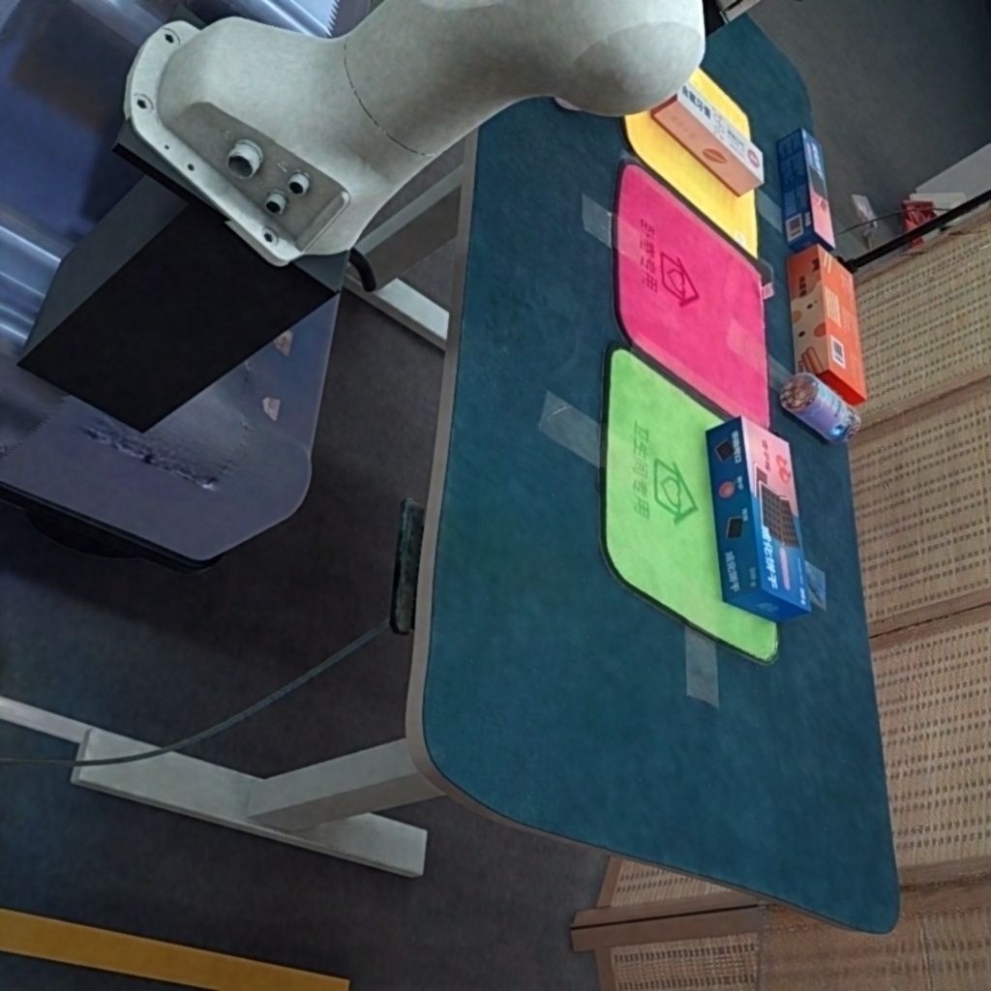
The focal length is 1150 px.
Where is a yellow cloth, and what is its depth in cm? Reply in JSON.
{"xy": [733, 216], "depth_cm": 156.1}
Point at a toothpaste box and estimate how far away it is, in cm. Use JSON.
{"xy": [676, 112], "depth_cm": 147.0}
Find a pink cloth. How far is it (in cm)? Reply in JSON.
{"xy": [708, 295], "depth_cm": 143.2}
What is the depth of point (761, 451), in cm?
129.2
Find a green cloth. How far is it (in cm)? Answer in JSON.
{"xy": [649, 420], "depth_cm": 124.2}
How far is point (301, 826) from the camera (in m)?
1.606
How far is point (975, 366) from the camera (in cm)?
219.5
